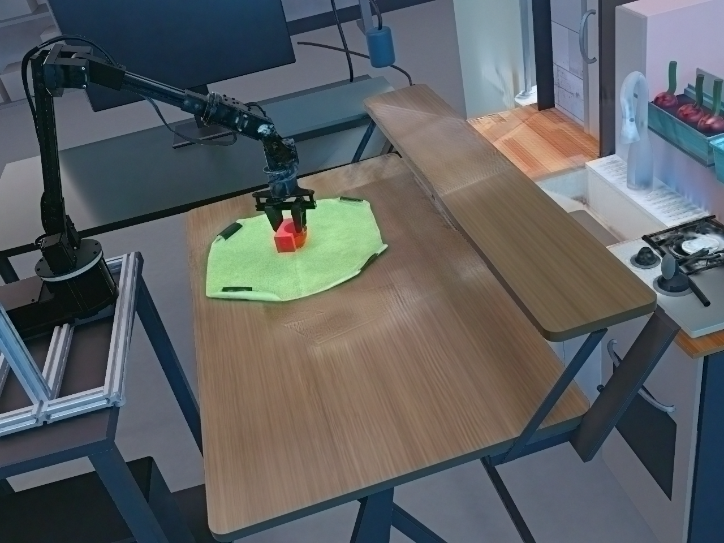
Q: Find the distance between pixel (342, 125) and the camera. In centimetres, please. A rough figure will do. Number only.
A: 180
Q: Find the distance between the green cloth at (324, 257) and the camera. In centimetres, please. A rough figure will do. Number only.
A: 115
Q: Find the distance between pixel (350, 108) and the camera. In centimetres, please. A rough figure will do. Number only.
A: 185
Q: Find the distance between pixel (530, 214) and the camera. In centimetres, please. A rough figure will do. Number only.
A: 89
